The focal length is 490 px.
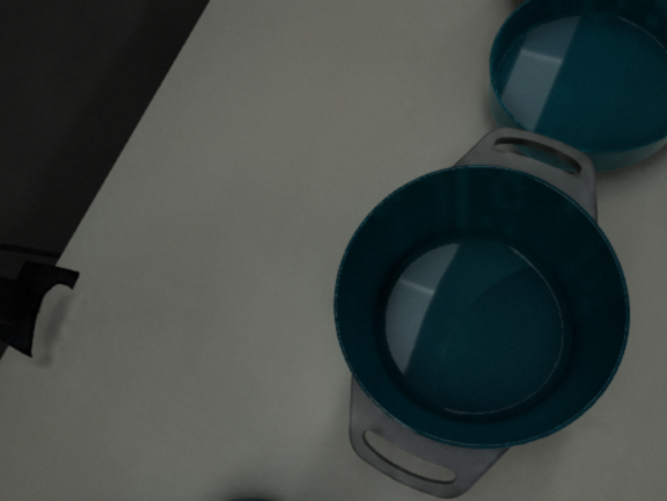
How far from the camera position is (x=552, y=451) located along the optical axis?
0.24m

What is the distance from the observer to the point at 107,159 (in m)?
0.58

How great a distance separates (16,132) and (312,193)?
33.6 centimetres

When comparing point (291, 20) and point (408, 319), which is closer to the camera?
point (408, 319)

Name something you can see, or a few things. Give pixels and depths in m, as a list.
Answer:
- teal pot (512, 318): 0.260 m

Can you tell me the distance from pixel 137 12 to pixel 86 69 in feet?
0.27

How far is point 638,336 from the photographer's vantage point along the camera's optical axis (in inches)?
9.55

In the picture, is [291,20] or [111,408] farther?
[291,20]

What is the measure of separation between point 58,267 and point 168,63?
35.7cm

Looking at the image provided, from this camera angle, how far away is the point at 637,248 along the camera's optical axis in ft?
0.83

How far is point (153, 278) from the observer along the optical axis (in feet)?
1.04

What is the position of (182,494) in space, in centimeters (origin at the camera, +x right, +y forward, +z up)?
(-8.3, 27.6, -13.4)

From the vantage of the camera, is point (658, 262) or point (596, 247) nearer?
point (596, 247)

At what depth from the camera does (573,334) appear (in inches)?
9.72

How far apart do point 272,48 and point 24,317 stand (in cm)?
23.8

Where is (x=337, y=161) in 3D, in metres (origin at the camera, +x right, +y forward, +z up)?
(0.003, 0.310, 0.056)

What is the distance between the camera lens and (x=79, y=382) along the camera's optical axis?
0.31m

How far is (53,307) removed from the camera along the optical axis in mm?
328
